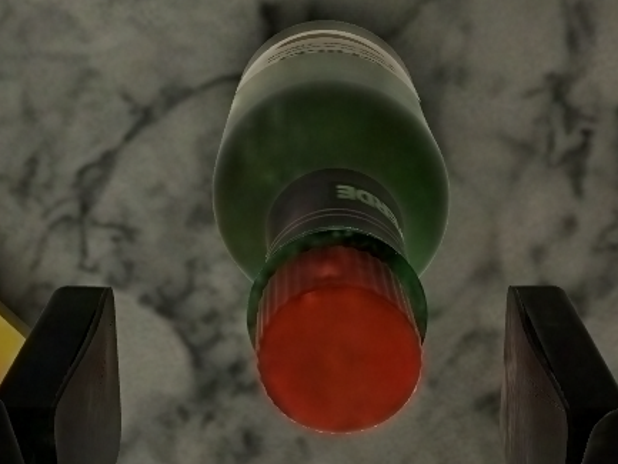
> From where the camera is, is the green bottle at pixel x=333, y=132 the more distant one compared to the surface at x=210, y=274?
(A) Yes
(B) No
(B) No
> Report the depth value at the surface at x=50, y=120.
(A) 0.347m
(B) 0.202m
(A) 0.347m
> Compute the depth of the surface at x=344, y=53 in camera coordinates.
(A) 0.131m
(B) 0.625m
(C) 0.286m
(C) 0.286m
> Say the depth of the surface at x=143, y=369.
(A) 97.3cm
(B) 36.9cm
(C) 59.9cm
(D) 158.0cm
(B) 36.9cm
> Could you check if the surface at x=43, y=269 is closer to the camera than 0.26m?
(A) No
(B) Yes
(A) No
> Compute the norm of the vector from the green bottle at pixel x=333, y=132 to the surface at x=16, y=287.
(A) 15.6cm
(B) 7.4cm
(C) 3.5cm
(A) 15.6cm
